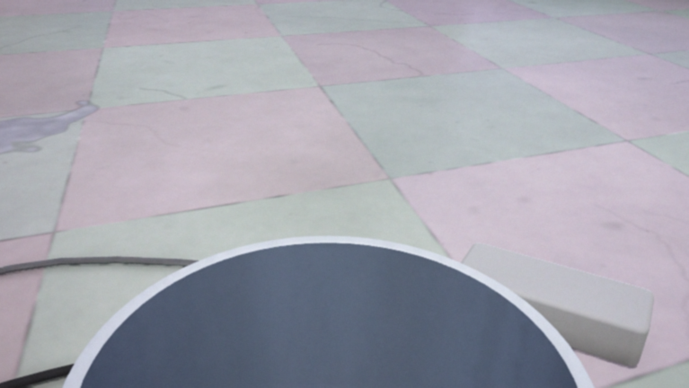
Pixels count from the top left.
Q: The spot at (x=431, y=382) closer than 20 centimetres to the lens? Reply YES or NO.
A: YES
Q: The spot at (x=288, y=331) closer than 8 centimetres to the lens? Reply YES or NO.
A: NO
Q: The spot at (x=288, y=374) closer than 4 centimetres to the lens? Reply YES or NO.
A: NO
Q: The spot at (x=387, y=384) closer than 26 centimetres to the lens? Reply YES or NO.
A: YES
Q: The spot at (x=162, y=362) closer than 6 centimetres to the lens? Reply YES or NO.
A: NO
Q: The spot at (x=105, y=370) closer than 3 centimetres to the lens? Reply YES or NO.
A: NO
